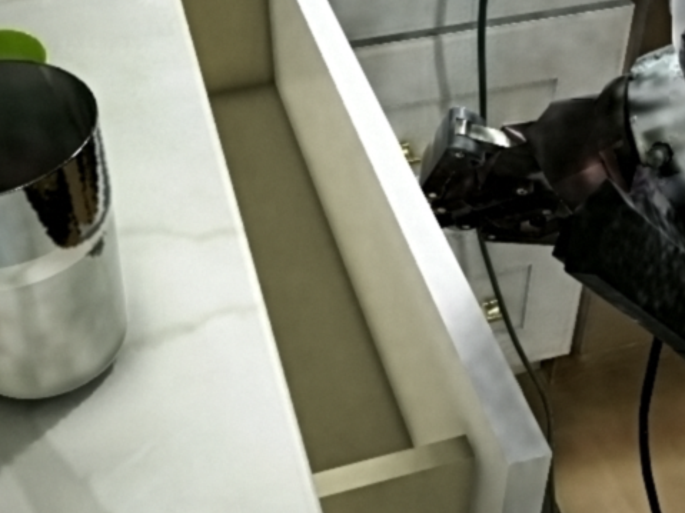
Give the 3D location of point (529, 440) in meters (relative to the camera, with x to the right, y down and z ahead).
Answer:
(0.075, 0.074, 0.411)

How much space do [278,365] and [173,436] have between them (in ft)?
0.14

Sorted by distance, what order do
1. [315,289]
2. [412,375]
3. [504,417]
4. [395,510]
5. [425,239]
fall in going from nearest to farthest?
[504,417], [395,510], [425,239], [412,375], [315,289]

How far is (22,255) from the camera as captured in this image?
296 mm

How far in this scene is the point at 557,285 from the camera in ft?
4.19

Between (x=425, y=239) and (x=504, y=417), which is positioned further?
(x=425, y=239)

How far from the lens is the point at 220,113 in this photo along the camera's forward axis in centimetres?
80.0

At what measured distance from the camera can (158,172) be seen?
436 mm

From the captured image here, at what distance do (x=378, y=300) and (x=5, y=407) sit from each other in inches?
10.93

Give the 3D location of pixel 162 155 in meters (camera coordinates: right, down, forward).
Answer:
(-0.077, -0.044, 0.444)

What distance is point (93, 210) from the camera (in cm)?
30.9

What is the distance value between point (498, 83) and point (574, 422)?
62.8cm

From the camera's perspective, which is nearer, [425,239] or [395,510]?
[395,510]

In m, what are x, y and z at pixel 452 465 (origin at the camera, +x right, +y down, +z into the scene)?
(0.048, 0.090, 0.449)

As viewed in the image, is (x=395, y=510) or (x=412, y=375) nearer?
(x=395, y=510)

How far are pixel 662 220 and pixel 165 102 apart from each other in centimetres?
24.2

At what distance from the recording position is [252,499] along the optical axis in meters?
0.32

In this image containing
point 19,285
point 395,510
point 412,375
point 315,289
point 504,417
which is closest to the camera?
point 19,285

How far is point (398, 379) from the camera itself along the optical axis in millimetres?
583

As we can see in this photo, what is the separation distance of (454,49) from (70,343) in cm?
71.7

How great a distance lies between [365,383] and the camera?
0.61 meters

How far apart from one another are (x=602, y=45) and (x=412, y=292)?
617mm

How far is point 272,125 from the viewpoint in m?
0.79
